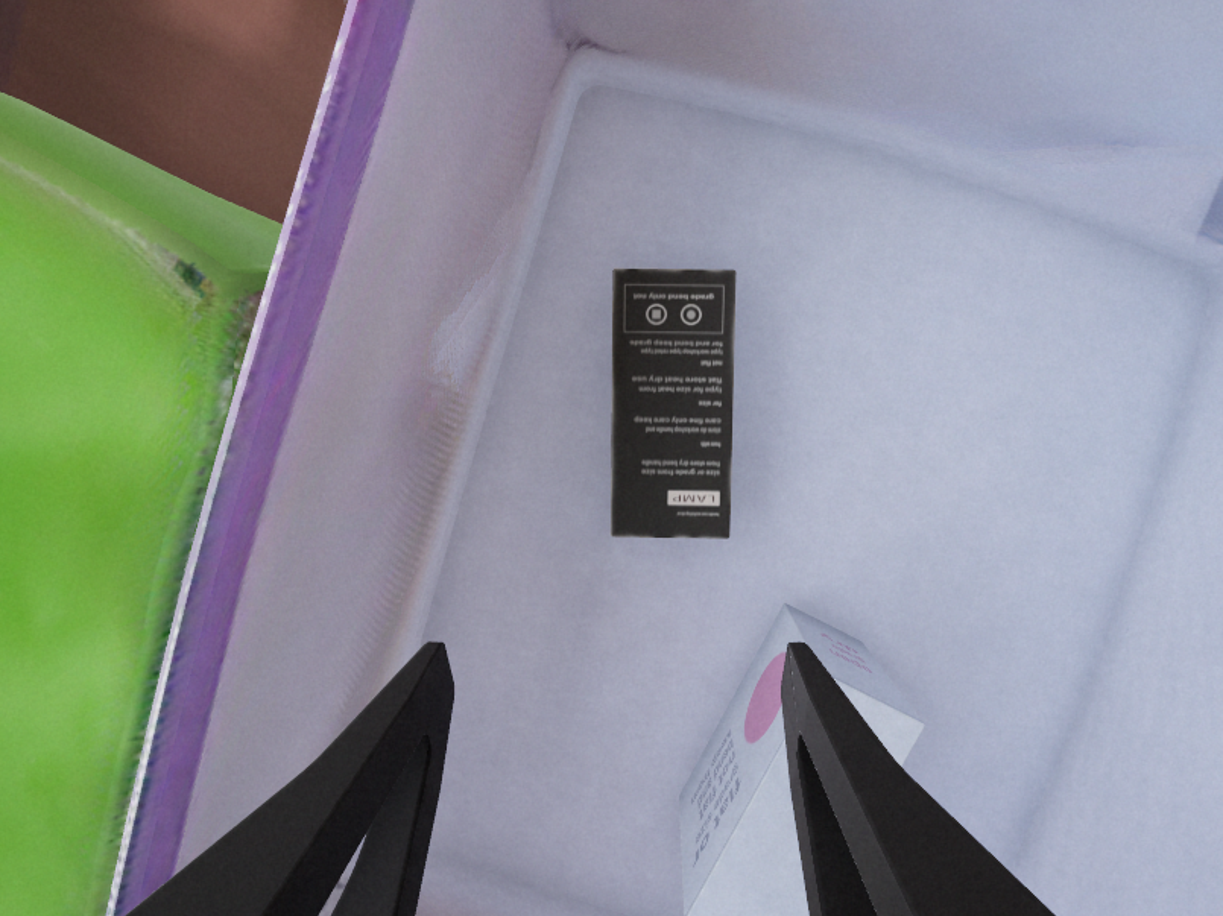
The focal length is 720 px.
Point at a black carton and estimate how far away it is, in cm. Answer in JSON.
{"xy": [672, 388], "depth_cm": 21.9}
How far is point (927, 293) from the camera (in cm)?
25.2
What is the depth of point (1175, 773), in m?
0.217
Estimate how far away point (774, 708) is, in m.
0.222
